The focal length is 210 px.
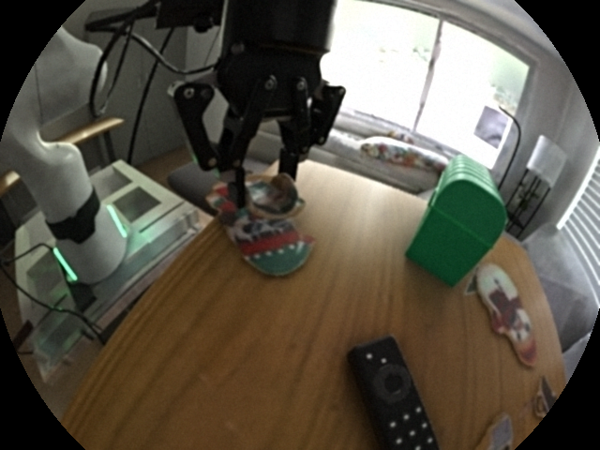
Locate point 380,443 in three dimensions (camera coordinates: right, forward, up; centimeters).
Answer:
(4.5, 6.8, -12.2)

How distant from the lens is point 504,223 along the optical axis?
11.5cm

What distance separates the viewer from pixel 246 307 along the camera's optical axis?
0.446 ft

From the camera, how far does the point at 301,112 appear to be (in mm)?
140

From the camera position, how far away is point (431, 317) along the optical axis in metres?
0.145

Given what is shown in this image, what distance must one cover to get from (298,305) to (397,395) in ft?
0.297

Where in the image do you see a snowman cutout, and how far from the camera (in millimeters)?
(517,323), 133 millimeters

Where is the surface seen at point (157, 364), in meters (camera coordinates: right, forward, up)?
(-0.087, 0.092, -0.086)

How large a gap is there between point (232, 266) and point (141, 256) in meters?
0.355

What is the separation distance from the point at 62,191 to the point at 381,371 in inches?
16.43

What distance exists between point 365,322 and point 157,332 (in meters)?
0.144

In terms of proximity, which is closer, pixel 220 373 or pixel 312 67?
pixel 220 373

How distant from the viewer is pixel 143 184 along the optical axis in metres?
0.529

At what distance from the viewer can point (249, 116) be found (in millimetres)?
118

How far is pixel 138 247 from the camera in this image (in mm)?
352

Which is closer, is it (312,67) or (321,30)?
(321,30)

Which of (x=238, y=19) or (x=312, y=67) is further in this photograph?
(x=312, y=67)

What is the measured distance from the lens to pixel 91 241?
0.788 ft

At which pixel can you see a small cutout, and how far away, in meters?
(269, 188), 0.196 meters

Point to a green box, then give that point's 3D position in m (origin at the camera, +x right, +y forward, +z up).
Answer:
(449,216), at (0.125, 0.149, 0.007)
